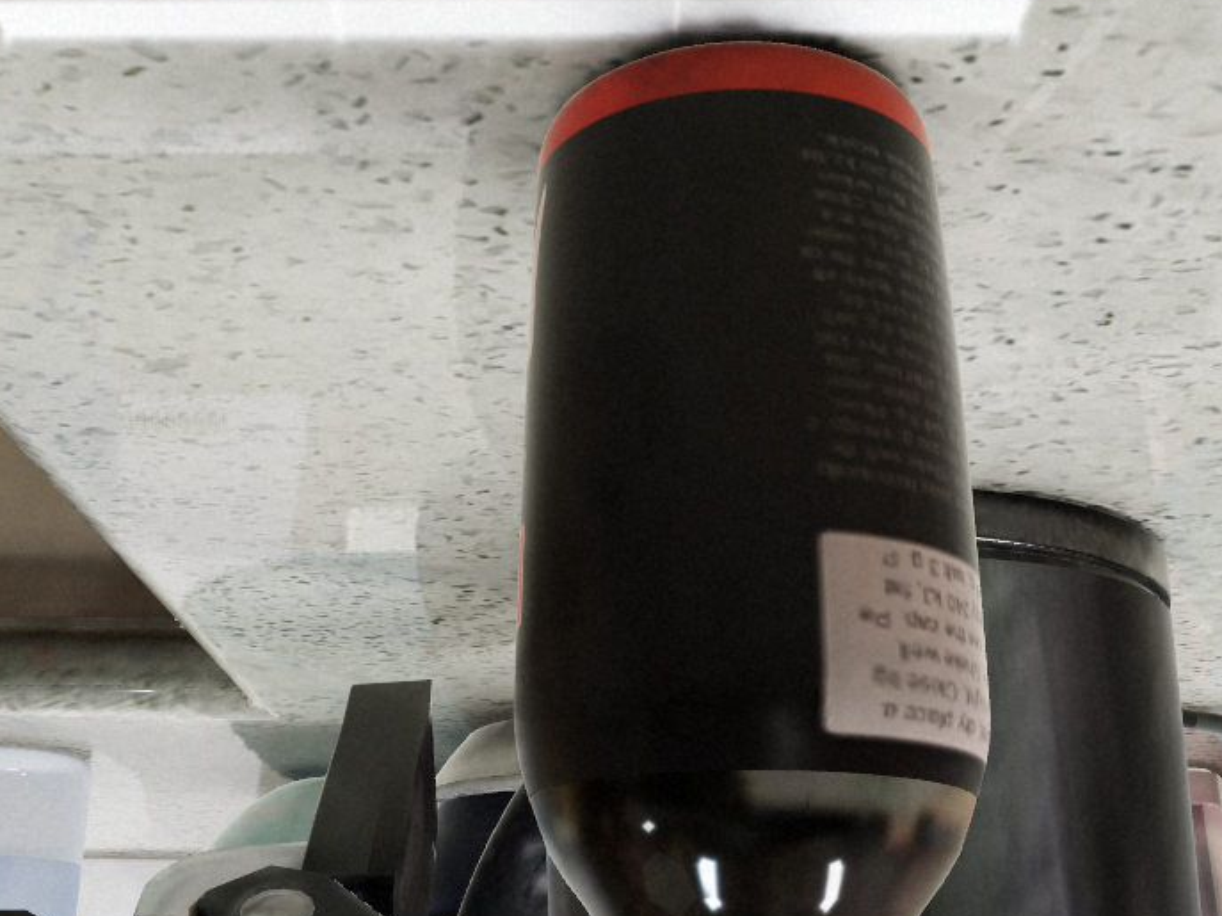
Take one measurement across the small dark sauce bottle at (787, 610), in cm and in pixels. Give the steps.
Actual size ≈ 4.9 cm
Endpoints: (518, 610), (981, 610)
Size in pixels = 981 - 518 = 463 px
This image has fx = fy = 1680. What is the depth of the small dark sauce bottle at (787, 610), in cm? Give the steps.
Depth = focal length * actual size / size in pixels = 1680 * 4.9 / 463 = 17.8 cm
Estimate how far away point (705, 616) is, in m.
0.167
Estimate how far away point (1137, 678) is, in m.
0.356
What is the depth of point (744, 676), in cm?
16.4
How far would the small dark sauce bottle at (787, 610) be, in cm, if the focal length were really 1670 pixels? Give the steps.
Depth = focal length * actual size / size in pixels = 1670 * 4.9 / 463 = 17.7 cm
